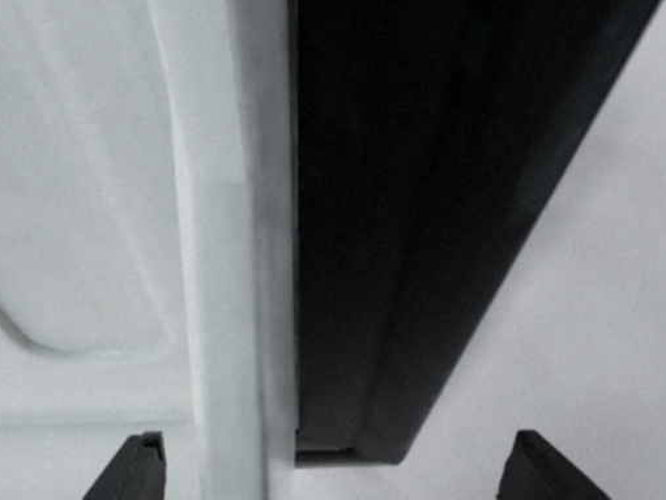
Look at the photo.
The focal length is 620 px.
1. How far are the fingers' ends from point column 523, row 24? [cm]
7.1 centimetres.
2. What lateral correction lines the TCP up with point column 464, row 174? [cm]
1.8 centimetres right.
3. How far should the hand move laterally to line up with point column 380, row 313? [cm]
1.3 centimetres right.
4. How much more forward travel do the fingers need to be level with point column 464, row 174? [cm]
1.6 centimetres.
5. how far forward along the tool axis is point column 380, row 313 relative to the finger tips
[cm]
3.6 centimetres.
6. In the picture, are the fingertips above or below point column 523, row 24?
Below.
